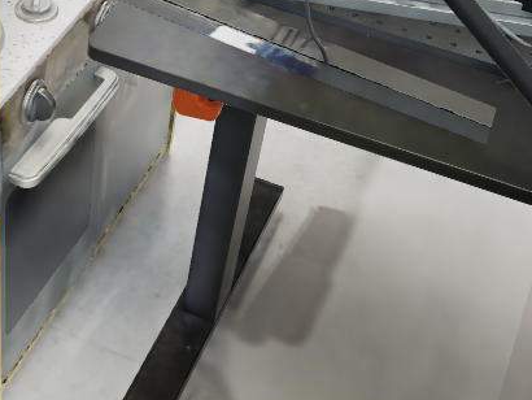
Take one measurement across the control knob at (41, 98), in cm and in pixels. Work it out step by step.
True span ≈ 4.5 cm
Edge pixels: (41, 83), (41, 120)
Apparent span = 120 - 83 = 37 px
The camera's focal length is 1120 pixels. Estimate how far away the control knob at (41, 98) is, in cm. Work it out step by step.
Depth = focal length * true span / apparent span = 1120 * 4.5 / 37 = 136.2 cm
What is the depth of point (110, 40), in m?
1.101
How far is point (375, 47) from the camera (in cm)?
112.5
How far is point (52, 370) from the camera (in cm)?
164.9
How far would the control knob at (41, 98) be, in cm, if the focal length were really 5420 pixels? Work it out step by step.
Depth = focal length * true span / apparent span = 5420 * 4.5 / 37 = 659.2 cm
